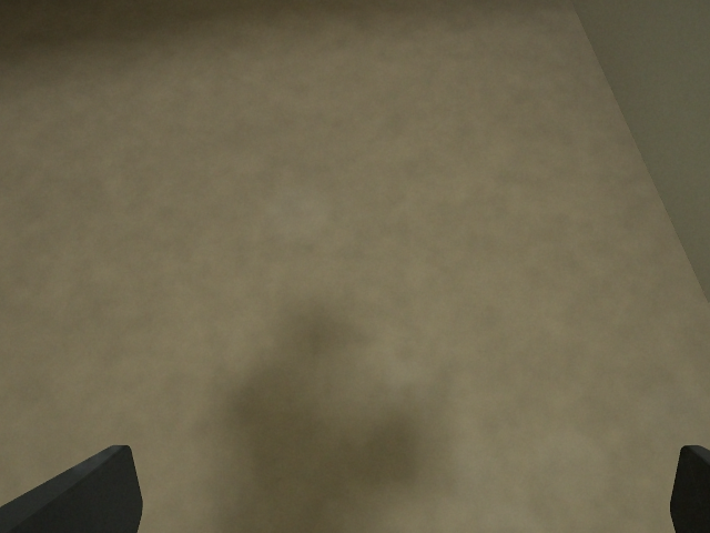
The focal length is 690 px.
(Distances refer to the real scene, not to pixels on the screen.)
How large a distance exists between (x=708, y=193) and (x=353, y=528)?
37.6 centimetres

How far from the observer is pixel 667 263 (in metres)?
0.588

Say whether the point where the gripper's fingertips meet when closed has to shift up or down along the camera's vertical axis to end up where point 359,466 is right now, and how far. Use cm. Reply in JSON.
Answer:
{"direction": "down", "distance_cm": 11.6}

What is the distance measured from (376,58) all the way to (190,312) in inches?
12.98

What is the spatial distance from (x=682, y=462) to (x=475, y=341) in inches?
18.13

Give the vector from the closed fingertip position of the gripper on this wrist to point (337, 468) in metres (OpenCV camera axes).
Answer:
(-0.021, 0.117, 0.408)

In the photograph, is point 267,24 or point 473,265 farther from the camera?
point 267,24

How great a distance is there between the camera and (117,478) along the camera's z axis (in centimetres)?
11.0

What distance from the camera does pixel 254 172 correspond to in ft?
2.170

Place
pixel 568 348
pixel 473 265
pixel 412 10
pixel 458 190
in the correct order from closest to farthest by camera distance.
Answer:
pixel 568 348, pixel 473 265, pixel 458 190, pixel 412 10

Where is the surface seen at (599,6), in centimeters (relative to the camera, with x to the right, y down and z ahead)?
(24.2, -25.8, 67.8)

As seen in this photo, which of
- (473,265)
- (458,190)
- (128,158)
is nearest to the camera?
(473,265)

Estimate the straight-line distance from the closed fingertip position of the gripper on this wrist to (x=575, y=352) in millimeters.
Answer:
473

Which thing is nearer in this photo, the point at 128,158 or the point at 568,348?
the point at 568,348

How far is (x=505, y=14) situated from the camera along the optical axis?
0.743 meters

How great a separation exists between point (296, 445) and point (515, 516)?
17.0 centimetres

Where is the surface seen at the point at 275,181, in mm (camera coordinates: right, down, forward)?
(-74, -80, 655)

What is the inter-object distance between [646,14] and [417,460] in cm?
42.2

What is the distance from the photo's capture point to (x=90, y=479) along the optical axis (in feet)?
0.331

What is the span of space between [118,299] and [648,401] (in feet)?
1.461

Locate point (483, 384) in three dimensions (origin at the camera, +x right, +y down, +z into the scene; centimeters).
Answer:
(10.2, 9.4, 54.7)

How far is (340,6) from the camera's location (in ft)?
2.507

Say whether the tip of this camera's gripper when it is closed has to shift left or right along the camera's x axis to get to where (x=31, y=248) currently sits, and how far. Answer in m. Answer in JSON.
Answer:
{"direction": "left", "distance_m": 0.299}

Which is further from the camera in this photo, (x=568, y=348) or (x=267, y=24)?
(x=267, y=24)

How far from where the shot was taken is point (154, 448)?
540mm

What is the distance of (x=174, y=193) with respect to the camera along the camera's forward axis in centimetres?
65.5

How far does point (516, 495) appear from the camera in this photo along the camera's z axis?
1.657 ft
